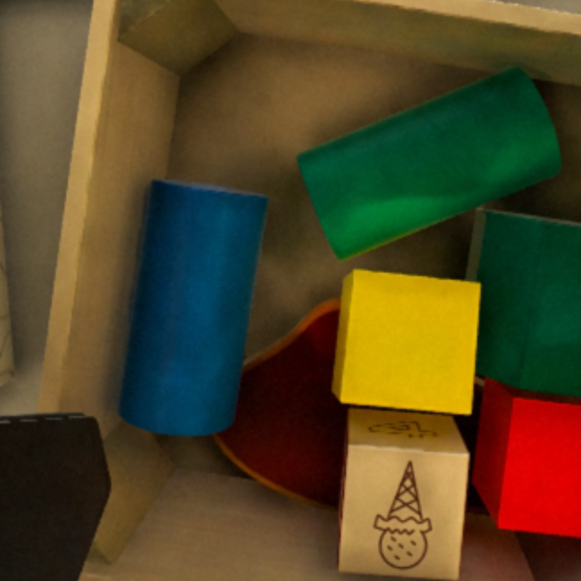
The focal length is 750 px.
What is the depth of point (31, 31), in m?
0.206
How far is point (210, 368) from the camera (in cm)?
18.0
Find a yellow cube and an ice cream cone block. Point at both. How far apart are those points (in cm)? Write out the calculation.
Yellow cube: at (425, 330), depth ≈ 16.6 cm
Ice cream cone block: at (379, 506), depth ≈ 16.3 cm
Gap in the image plane ≈ 3.9 cm
Depth gap = 16.6 − 16.3 = 0.3 cm
Total distance = √(gap in the image plane² + depth gap²) = √(3.9² + 0.3²) = 3.9 cm
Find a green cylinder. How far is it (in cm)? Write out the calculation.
Position in the image: (363, 187)
Opposite edges: (314, 209), (548, 115)
Apparent size = √((548 − 314)² + (209 − 115)²) = 252 px
Physical size ≈ 5.9 cm
Distance from the camera = focal length × physical size ÷ apparent size = 750 × 5.9 ÷ 252 = 17.6 cm
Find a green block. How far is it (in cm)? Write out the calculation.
Position in the image: (526, 280)
Opposite edges: (535, 390), (562, 220)
Apparent size = √((562 − 535)² + (390 − 220)²) = 172 px
Physical size ≈ 3.8 cm
Distance from the camera = focal length × physical size ÷ apparent size = 750 × 3.8 ÷ 172 = 16.6 cm
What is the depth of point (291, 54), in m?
0.202
